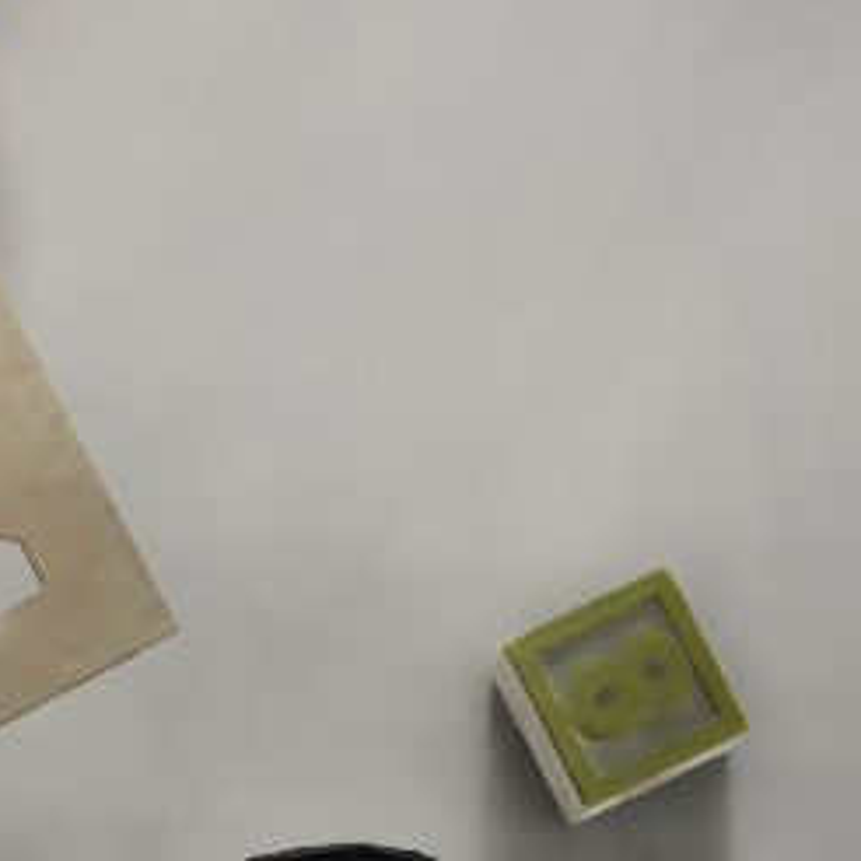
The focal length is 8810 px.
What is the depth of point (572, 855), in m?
1.432
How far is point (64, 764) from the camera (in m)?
1.435
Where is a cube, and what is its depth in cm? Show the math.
Pixel: (589, 715)
Edge pixels: (574, 606), (661, 779)
Apparent size = sqrt((661 - 574)**2 + (779 - 606)**2) = 194 px
True size ~ 3.1 cm
Distance = focal length * true size / apparent size = 8810 * 3.1 / 194 = 140.8 cm
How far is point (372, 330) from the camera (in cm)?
144.6
